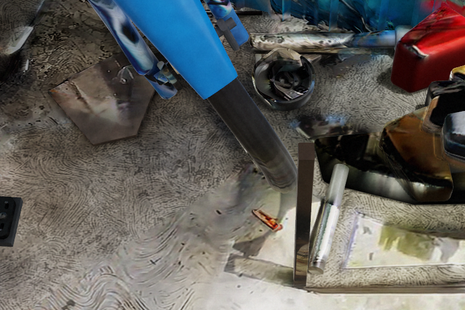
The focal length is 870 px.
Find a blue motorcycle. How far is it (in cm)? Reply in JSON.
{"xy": [208, 65], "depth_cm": 106.0}
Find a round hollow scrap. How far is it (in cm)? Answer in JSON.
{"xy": [287, 76], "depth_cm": 162.3}
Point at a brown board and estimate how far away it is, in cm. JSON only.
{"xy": [92, 107], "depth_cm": 160.8}
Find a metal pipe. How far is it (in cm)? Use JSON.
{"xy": [279, 40], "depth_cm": 165.8}
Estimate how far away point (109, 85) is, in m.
1.633
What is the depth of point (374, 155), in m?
1.563
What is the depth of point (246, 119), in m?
1.156
